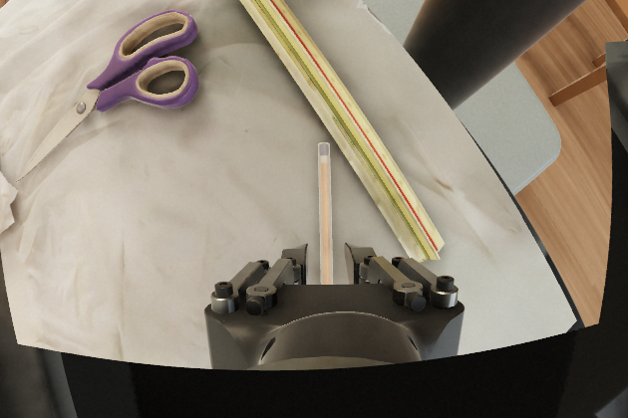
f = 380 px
The gap from the gripper tips to the purple handled scissors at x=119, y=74 is around 19.3 cm.
The straight-line distance between the gripper tips and the yellow triangular ruler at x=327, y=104 is 9.2 cm.
To point right at the spot at x=84, y=51, the image-frame shift for the gripper is up.
Relative to the gripper's fingertips, the spot at x=177, y=182 is positioned 10.2 cm left, 4.0 cm up and 1.5 cm forward.
Taken left-right from the claw, the spot at x=84, y=51 is located 19.7 cm left.
The range from the camera to the spot at x=84, y=51 is 26.4 cm.
The off-center distance of the spot at x=384, y=27 from the gripper centerline is 4.4 cm right.
